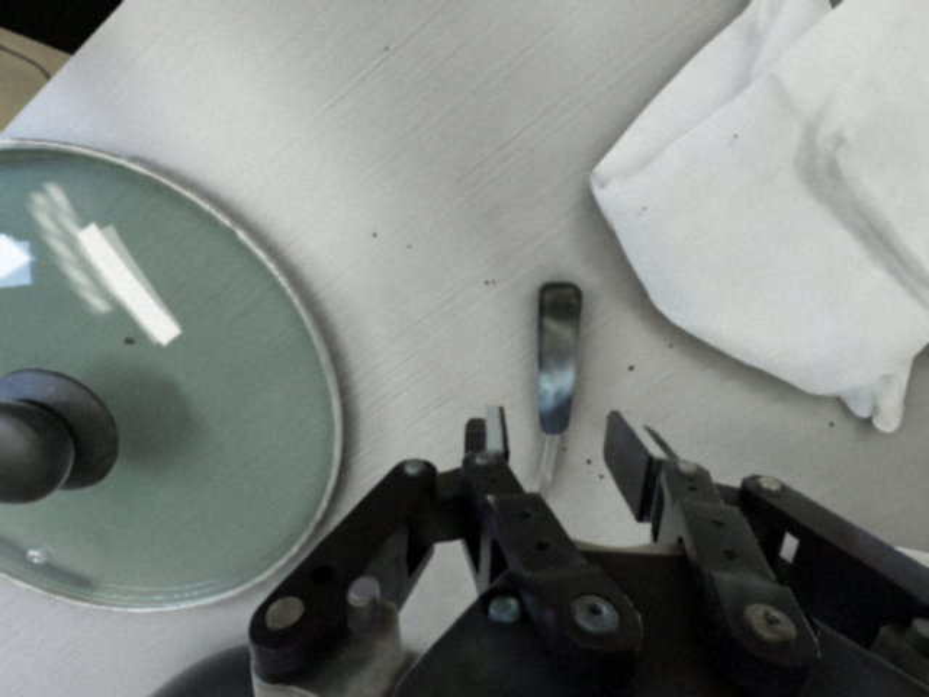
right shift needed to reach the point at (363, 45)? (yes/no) no
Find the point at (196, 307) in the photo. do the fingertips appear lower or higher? lower
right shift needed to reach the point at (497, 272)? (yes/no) no
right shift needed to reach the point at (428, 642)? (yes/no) no
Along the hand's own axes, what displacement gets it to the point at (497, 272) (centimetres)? left: 1.9 centimetres, then up: 4.9 centimetres, then forward: 6.0 centimetres
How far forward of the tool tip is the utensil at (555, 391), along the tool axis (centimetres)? 4.4 centimetres
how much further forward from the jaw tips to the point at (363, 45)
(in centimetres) 6.2 centimetres
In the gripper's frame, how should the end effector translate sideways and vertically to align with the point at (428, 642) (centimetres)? left: 5.6 centimetres, then down: 17.7 centimetres
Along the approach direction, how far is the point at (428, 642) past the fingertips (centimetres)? 5.5 centimetres
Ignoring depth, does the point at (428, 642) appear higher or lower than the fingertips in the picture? lower
